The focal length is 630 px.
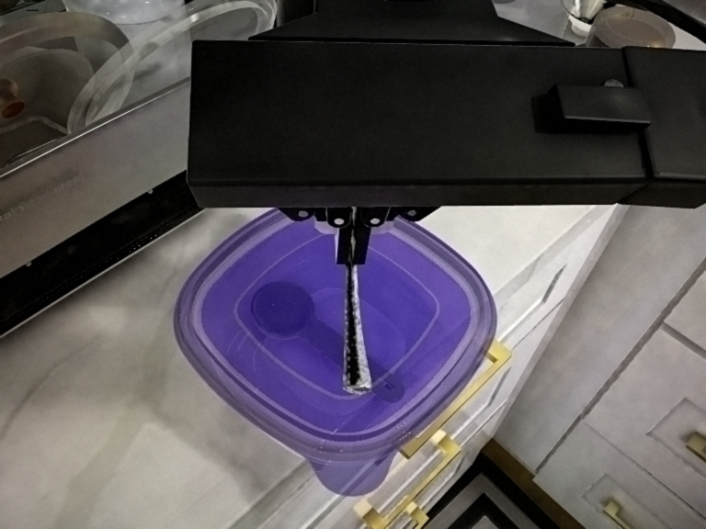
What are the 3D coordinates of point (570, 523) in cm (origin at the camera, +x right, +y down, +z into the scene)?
(44.1, 52.7, 127.1)

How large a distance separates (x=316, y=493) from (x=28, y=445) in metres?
0.20

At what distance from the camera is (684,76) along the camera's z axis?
165mm

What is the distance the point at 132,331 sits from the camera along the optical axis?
0.42m

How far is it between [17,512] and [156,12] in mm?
314

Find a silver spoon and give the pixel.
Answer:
(356, 373)

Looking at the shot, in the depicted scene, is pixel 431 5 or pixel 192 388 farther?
pixel 192 388

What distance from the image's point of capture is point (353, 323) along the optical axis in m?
0.32

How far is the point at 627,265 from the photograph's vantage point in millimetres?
788

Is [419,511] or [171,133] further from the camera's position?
[419,511]

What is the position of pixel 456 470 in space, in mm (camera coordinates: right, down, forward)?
(180, 360, 1093)

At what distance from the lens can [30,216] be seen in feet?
1.15

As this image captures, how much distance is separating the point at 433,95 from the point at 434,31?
21mm

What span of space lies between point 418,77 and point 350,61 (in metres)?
0.02

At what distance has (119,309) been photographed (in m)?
0.43

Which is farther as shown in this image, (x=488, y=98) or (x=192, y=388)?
(x=192, y=388)

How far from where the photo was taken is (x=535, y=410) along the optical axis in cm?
109.8

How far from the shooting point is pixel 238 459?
36.9cm
